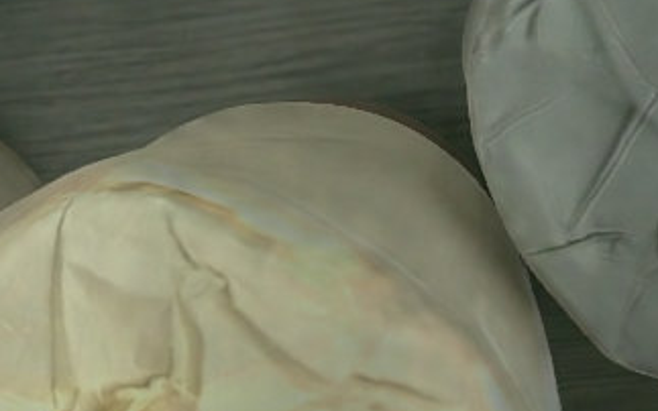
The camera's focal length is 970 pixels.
Query: What's the camera depth reading for pixel (133, 196)?
1) 815 millimeters
2) 431 millimeters
3) 228 millimeters
4) 121 millimeters
Result: 4
Query: What's the camera depth reading for pixel (614, 332)?
1) 634 millimeters
2) 76 millimeters
3) 154 millimeters
4) 312 millimeters
Result: 3
Query: What's the camera depth reading for pixel (66, 155)?
1) 185 millimeters
2) 276 millimeters
3) 412 millimeters
Result: 2
